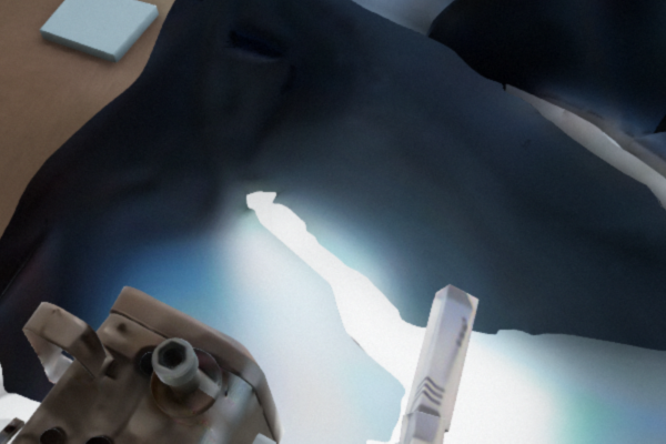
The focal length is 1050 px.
> How far into the scene is the machine lamp, counting from the camera? Give it in m. Round it. Return JSON.
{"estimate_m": 0.45}
> What's the as-the-crow-flies distance from the machine lamp located at (425, 421) to the screw located at (172, 361)? Give it in m. Round it. Return JSON.
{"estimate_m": 0.13}
